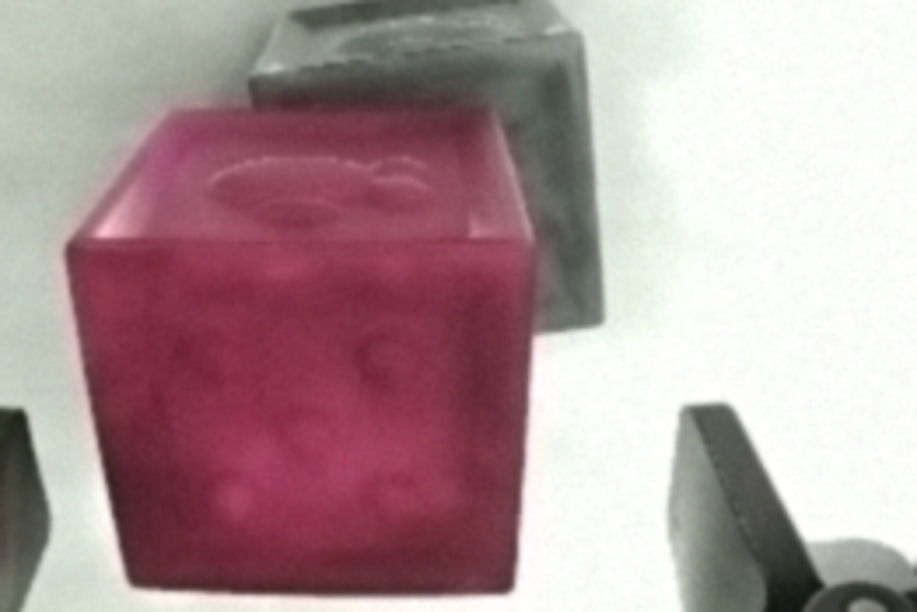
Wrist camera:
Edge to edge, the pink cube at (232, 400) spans 0.053m.
